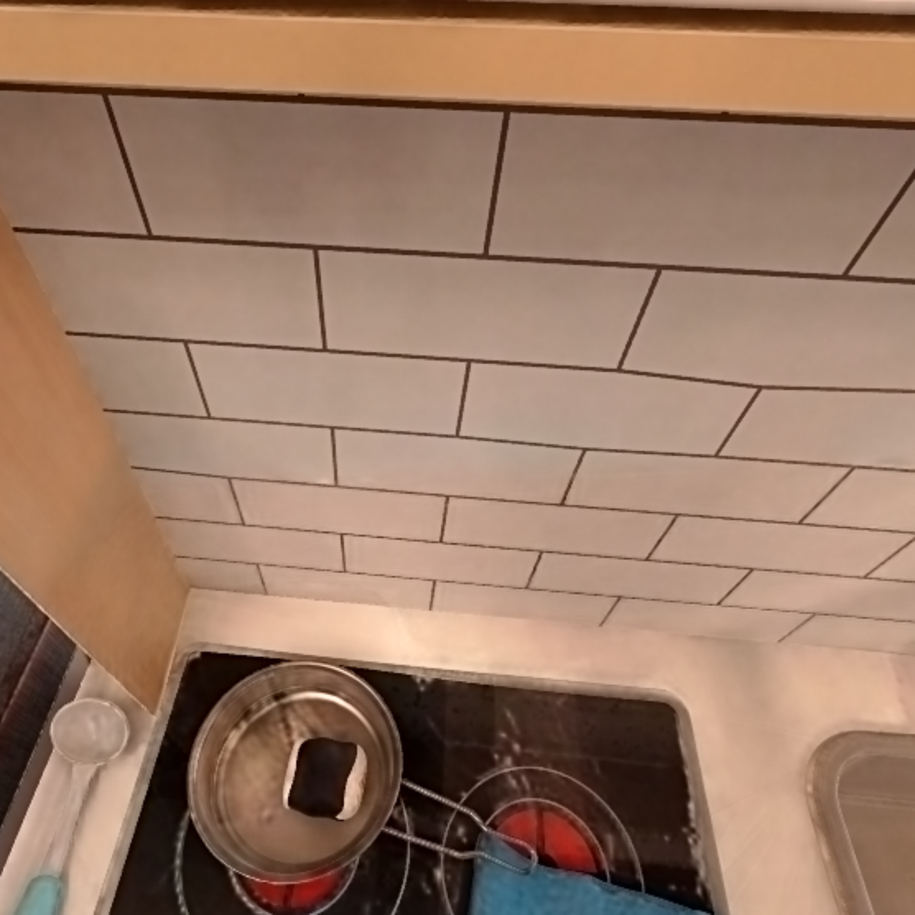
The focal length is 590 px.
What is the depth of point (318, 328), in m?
0.197
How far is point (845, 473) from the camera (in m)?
0.226
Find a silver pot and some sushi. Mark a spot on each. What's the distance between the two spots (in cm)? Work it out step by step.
Silver pot: at (262, 851), depth ≈ 27.3 cm
Sushi: at (323, 779), depth ≈ 26.4 cm
Offset across the image ≈ 4.7 cm
Depth offset = 27.3 - 26.4 = 0.9 cm
Total distance = √(offset across the image² + depth offset²) = √(4.7² + 0.9²) = 4.8 cm
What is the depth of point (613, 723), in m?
0.310
